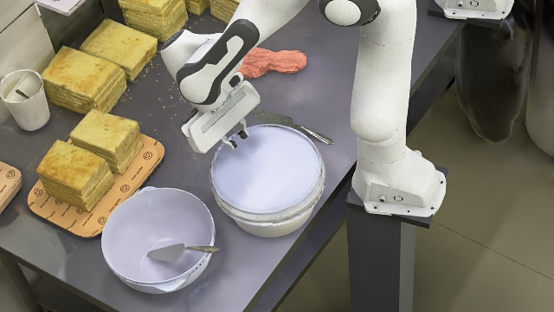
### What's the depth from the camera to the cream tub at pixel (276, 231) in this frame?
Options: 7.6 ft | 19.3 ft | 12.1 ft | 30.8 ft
7.6 ft

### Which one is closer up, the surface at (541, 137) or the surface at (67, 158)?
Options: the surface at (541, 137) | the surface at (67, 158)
the surface at (67, 158)

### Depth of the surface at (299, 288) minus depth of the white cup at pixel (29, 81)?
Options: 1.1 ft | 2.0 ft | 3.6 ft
2.0 ft

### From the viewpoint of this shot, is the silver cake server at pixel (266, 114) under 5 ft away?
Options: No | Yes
No

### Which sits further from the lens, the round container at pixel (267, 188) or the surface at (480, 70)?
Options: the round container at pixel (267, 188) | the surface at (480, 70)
the surface at (480, 70)

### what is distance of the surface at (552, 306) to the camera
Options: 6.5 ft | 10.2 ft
10.2 ft

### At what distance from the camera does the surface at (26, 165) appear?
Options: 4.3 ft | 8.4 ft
8.4 ft

